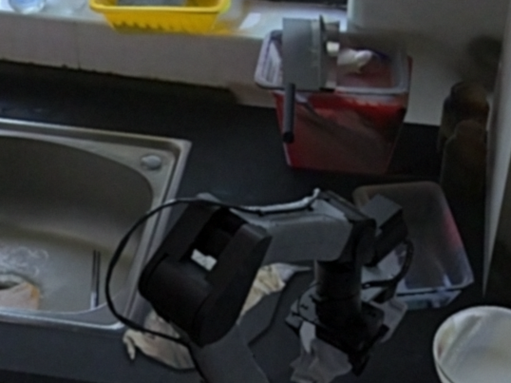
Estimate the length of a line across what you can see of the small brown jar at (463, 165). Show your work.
True size: about 12.7 cm
Edges: (457, 200), (471, 120)
Size in the image = sqrt((471 - 457)^2 + (200 - 120)^2) = 81 px
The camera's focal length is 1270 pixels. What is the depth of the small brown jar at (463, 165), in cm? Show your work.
Depth = focal length * true size / size in the image = 1270 * 12.7 / 81 = 199.1 cm
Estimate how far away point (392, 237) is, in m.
1.530
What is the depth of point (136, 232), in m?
2.064
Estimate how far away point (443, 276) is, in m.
1.805
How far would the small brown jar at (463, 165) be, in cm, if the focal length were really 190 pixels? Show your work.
Depth = focal length * true size / size in the image = 190 * 12.7 / 81 = 29.8 cm
